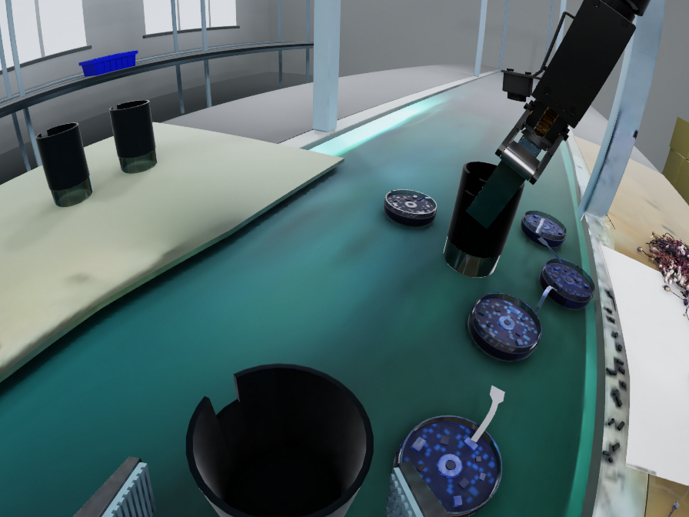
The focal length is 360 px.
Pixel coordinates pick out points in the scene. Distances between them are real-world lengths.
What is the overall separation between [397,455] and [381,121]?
0.772 metres

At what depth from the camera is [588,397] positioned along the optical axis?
24.1cm

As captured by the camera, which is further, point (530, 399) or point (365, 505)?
point (530, 399)

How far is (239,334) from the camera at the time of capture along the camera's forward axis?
269 mm

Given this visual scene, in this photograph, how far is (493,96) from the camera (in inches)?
58.69

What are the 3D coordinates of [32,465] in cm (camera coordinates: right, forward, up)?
(-19.6, 14.4, -13.8)

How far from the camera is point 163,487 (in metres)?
0.163

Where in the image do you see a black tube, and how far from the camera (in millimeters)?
(71, 178), 356 millimeters

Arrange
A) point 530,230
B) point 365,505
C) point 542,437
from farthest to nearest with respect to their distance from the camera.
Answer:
point 530,230 > point 542,437 > point 365,505

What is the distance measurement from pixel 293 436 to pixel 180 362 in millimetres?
122

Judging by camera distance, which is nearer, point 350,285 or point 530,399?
point 530,399

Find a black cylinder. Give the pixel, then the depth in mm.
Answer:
(297, 466), 163 mm

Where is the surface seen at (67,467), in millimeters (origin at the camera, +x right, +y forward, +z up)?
(-169, 153, -134)

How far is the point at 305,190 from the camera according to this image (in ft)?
1.583

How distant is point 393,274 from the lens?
34.9 cm

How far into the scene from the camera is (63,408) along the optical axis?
185 mm

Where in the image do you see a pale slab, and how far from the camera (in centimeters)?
(14, 291), 23.8 centimeters

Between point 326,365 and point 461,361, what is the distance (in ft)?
0.348

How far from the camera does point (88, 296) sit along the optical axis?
9.86 inches

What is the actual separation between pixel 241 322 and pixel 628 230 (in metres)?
0.584
